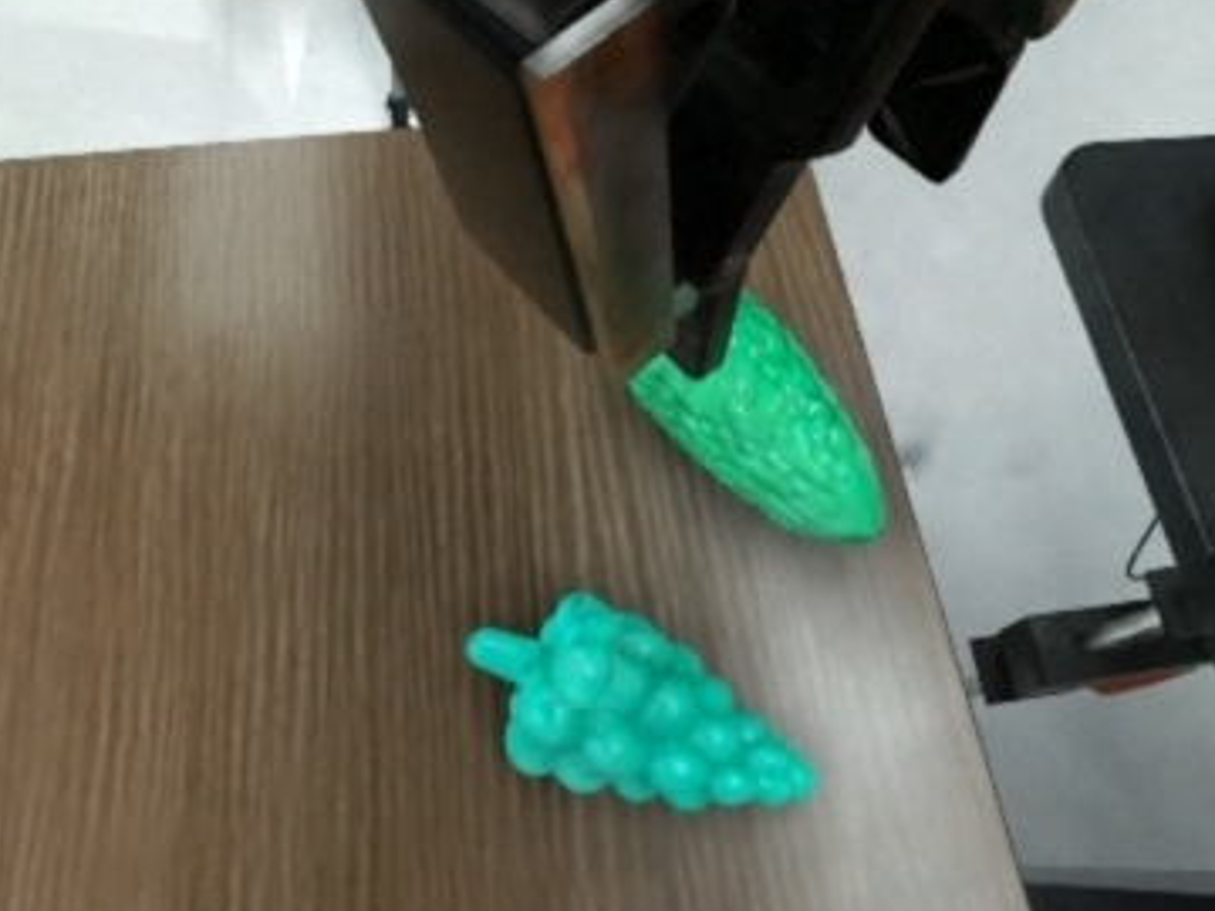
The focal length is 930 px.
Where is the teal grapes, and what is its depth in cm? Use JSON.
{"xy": [653, 696], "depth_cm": 20.3}
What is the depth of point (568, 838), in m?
0.218
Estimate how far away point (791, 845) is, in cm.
22.2
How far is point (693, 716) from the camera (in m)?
0.204
